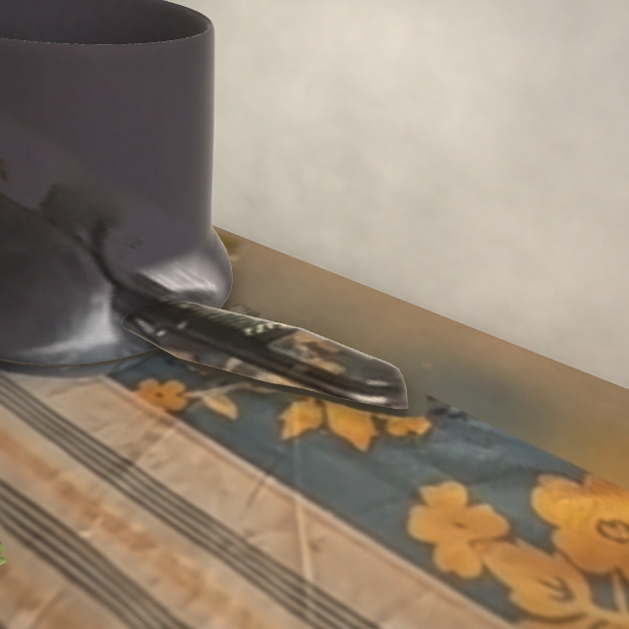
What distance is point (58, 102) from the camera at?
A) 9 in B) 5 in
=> A)
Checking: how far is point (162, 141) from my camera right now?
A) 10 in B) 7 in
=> A)
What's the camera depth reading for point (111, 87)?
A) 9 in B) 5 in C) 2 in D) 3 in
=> A)
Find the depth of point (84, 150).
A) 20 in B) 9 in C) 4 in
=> B)
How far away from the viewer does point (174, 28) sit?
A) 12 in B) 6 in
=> A)
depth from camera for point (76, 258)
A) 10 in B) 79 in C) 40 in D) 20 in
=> A)
